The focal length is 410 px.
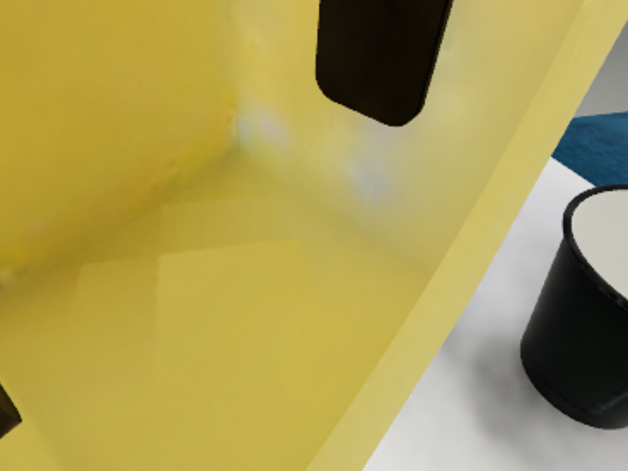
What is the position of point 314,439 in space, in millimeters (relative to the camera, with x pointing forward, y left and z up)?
(69, 0, -32)

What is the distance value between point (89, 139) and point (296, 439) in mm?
65

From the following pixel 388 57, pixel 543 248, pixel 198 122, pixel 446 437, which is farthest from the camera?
pixel 543 248

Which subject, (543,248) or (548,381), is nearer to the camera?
(548,381)

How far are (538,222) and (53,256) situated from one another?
1.047 feet

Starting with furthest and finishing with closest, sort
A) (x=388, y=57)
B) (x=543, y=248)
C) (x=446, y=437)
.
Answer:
(x=543, y=248), (x=446, y=437), (x=388, y=57)

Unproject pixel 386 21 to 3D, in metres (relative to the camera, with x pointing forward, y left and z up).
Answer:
(0.062, -0.011, 0.034)

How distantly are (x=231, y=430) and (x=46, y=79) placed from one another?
0.065 m

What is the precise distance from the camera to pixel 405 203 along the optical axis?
0.280ft

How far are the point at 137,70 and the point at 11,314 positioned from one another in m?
0.053

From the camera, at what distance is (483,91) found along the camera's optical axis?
0.204 feet

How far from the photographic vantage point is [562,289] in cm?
17.7

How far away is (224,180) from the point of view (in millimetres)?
109

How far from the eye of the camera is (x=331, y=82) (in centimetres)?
7.6

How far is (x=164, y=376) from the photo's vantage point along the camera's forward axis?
73mm

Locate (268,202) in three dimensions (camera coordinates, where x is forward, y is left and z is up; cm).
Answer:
(10.4, 1.2, 0.9)

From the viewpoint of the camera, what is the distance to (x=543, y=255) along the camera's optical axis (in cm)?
29.0

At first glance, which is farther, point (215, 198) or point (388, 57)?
point (215, 198)

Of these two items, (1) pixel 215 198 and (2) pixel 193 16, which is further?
(1) pixel 215 198

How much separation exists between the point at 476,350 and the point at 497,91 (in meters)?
0.205

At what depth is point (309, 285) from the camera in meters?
0.088

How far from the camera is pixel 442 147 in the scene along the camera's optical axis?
0.072 metres

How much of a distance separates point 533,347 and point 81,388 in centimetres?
20.6
